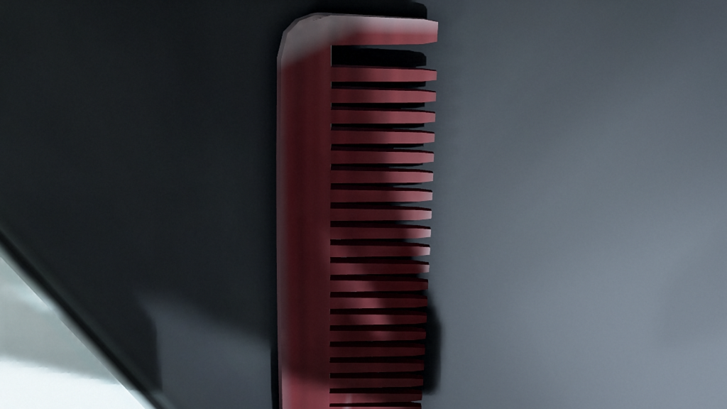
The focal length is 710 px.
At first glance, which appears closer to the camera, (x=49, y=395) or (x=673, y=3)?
(x=673, y=3)

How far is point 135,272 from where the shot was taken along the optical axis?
114mm

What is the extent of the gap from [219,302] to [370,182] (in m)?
0.033

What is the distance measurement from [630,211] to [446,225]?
0.029 meters

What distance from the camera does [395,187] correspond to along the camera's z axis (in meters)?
0.106

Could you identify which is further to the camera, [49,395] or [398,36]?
[49,395]

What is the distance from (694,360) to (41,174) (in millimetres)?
110

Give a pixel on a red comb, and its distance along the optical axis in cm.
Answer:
(317, 253), 10.8 cm

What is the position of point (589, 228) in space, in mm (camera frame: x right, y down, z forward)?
(36, 4, 112)

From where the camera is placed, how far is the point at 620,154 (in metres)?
0.107

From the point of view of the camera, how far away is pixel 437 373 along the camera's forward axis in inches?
4.78

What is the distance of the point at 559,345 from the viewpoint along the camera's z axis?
12.0 cm

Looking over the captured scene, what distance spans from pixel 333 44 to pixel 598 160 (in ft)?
0.144

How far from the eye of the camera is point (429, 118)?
101 millimetres

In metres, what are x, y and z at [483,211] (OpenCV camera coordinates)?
(0.019, 0.001, 0.111)

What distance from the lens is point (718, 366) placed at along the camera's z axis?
0.121 meters

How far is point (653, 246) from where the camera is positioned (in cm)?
11.3
